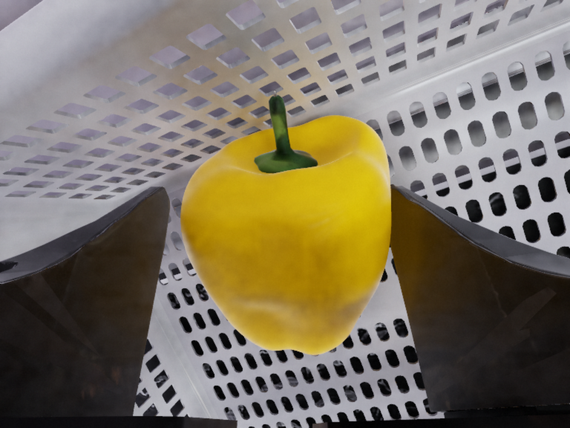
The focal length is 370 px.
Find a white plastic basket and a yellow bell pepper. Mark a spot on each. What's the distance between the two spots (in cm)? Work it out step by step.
White plastic basket: pixel (70, 38), depth ~ 7.4 cm
Yellow bell pepper: pixel (276, 280), depth ~ 11.1 cm
Offset across the image ~ 6.7 cm
Depth offset = 11.1 - 7.4 = 3.7 cm
Distance = sqrt(offset across the image**2 + depth offset**2) = sqrt(6.7**2 + 3.7**2) = 7.7 cm
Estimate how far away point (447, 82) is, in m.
0.150
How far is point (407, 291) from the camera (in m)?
0.132
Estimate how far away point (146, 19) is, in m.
0.073
